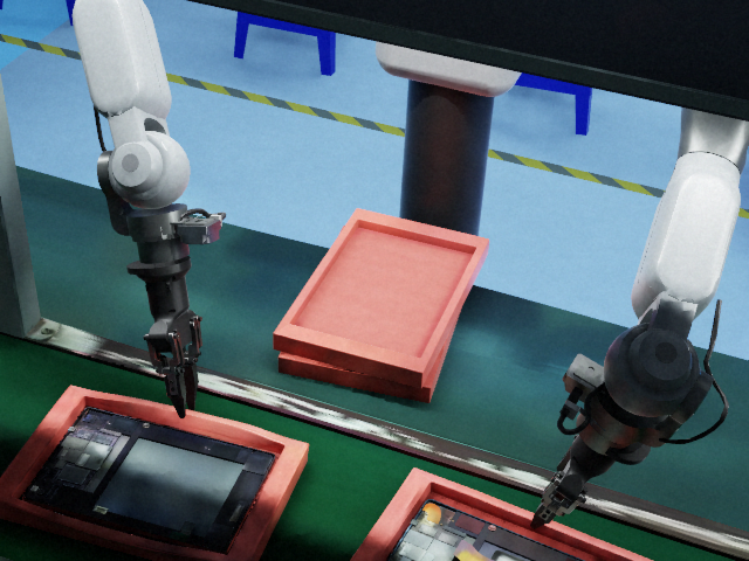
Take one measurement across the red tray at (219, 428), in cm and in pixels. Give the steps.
Actual size ~ 33.5 cm
Edge pixels: (21, 447), (281, 512)
Size in pixels = sqrt((281 - 21)**2 + (512 - 447)**2) = 268 px
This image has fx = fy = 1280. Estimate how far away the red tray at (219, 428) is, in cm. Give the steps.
Distance from the camera = focal length * actual size / size in pixels = 1280 * 33.5 / 268 = 160.0 cm
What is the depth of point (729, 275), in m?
3.209
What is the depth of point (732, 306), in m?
3.106
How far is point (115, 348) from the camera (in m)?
1.756
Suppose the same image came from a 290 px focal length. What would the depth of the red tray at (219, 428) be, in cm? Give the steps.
Distance from the camera = focal length * actual size / size in pixels = 290 * 33.5 / 268 = 36.2 cm
